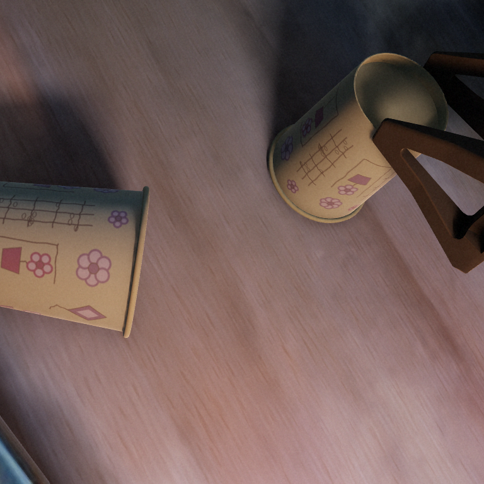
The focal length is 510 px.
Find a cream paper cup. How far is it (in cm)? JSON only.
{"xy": [318, 145], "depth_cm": 27.8}
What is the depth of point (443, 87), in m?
0.267
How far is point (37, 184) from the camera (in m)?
0.230
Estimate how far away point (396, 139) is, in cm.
23.5
